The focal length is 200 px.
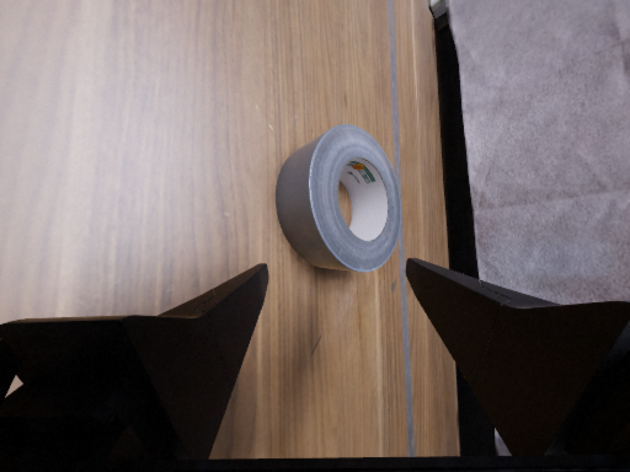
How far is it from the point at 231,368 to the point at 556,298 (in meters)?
0.522

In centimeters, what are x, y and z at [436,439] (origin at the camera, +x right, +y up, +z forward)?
(23.6, -39.6, 38.0)

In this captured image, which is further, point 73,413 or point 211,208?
point 211,208

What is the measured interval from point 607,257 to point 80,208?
612 mm

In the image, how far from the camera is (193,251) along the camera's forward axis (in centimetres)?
13.7

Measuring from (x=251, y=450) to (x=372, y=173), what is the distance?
268 millimetres

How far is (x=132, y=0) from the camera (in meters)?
0.123

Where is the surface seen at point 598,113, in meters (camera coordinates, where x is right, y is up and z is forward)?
(0.454, 0.196, 0.313)

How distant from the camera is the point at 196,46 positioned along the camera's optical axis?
0.477 feet

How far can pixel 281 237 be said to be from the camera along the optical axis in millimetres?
183

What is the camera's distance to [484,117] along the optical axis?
0.415 meters

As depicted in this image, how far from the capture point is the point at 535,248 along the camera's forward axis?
0.358m

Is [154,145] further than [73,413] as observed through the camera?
Yes

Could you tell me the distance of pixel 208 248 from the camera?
14.3 centimetres

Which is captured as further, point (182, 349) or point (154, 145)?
point (154, 145)

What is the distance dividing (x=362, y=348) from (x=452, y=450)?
447 millimetres

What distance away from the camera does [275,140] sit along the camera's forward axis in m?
0.184
